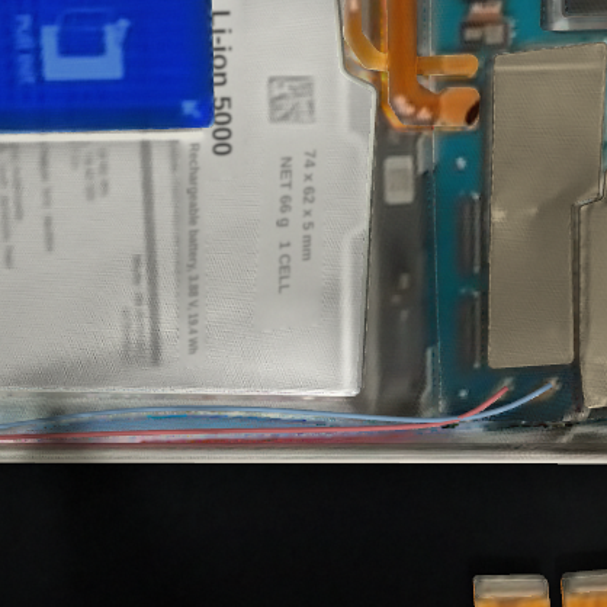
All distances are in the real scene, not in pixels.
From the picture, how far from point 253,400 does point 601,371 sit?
0.046m

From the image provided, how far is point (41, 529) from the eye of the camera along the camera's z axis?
6.23 inches

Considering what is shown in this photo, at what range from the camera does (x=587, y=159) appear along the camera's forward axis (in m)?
0.131

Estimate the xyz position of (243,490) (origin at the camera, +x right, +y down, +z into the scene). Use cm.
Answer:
(-0.8, 2.6, 15.4)

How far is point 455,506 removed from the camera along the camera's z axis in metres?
0.150

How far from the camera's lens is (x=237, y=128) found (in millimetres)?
136

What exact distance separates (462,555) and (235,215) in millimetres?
58

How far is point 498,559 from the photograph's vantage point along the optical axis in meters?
0.151

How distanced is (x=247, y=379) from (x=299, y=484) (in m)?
0.020

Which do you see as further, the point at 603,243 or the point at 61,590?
the point at 61,590

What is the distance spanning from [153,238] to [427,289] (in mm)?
36

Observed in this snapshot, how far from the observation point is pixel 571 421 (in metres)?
0.140

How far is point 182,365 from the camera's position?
14.3cm

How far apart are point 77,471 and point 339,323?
0.149 ft

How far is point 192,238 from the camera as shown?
0.139 metres

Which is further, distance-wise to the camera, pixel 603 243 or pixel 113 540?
pixel 113 540

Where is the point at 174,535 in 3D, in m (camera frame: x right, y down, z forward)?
(-0.018, 0.033, 0.156)

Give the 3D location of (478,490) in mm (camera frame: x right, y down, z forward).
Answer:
(24, 26, 150)

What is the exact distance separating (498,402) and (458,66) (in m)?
0.044

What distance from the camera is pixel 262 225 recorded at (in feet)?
0.453
